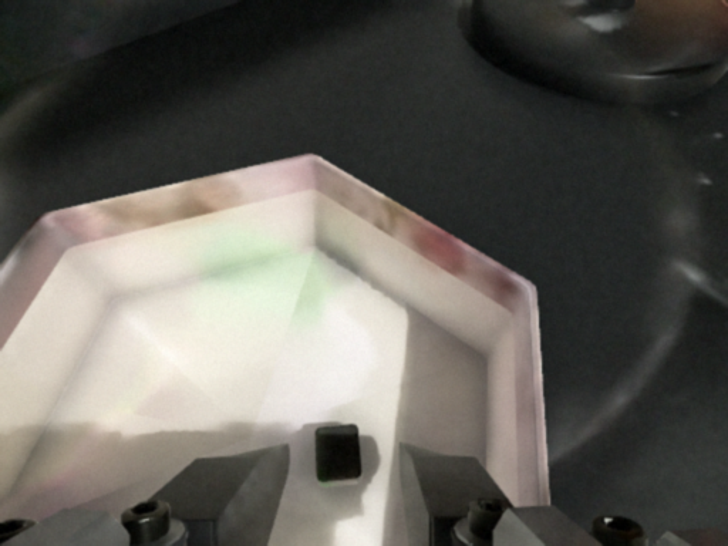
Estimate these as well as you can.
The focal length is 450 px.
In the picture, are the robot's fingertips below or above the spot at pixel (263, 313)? below
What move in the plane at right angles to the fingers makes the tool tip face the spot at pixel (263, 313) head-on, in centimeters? 3 to the left / 3 up
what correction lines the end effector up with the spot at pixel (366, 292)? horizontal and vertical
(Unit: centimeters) 1 to the right / 4 up
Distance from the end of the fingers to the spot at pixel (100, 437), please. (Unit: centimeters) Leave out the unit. 7
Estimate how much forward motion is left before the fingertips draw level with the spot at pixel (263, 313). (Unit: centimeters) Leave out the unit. 3
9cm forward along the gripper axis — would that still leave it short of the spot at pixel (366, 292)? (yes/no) no
